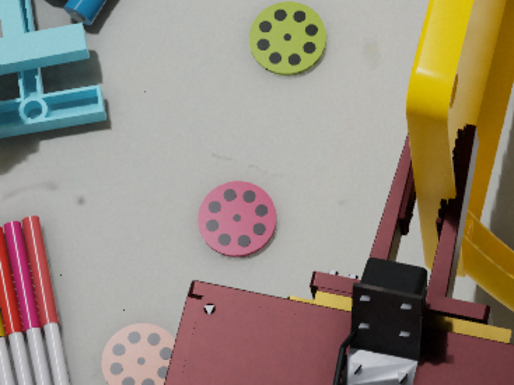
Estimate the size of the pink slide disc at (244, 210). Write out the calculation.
True size ≈ 3.4 cm
Opposite edges: (210, 246), (264, 191)
Size in the image = √((264 − 210)² + (246 − 191)²) = 77 px
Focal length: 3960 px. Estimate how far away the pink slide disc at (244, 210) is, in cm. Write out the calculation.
Depth = focal length × true size / size in the image = 3960 × 3.4 / 77 = 174.9 cm
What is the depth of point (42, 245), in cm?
169.8
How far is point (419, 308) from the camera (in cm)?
149.9
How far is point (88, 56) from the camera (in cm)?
171.9
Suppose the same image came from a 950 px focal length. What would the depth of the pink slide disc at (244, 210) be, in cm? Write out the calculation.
Depth = focal length × true size / size in the image = 950 × 3.4 / 77 = 41.9 cm
